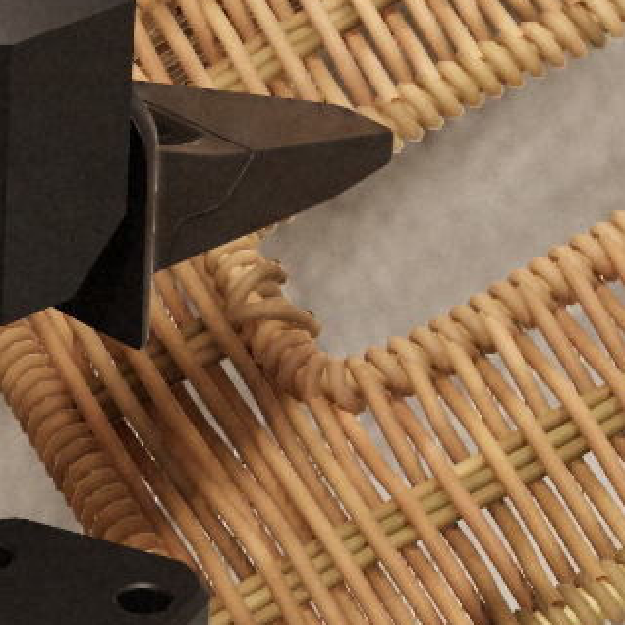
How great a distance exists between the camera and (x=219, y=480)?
0.72 metres

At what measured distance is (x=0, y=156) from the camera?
59.8 centimetres

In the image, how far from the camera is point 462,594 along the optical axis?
0.71 m

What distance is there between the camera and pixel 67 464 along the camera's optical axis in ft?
2.39

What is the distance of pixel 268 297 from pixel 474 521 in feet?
0.15

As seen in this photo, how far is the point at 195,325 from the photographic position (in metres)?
0.74

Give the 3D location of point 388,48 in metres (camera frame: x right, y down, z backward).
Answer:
(0.010, -0.035, -0.757)

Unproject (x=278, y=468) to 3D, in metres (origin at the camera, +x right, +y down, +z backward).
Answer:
(-0.004, 0.020, -0.721)

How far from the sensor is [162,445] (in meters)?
0.73

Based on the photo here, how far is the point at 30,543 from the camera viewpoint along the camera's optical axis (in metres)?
0.59

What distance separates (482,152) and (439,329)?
0.15 meters

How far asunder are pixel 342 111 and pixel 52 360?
0.07m

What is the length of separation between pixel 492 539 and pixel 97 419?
0.186ft

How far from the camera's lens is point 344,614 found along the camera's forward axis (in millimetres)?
709
